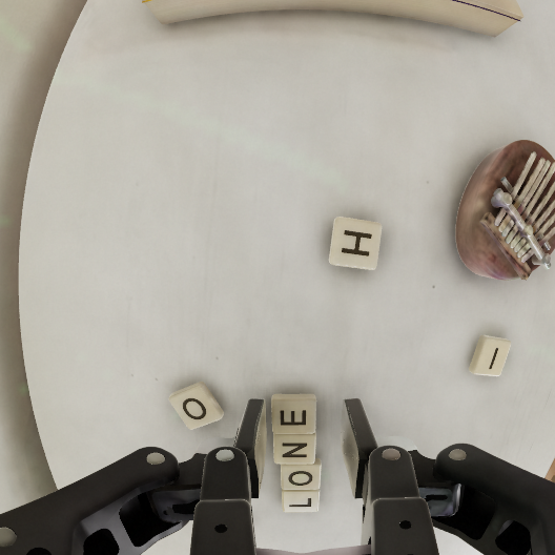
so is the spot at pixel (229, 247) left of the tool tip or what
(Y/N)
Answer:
Y
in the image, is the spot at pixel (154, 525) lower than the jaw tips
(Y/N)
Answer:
Y
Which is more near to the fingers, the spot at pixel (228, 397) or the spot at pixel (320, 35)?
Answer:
the spot at pixel (228, 397)
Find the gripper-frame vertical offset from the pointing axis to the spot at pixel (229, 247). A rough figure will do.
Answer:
up by 7 cm
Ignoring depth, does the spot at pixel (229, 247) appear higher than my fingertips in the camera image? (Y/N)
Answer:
Y
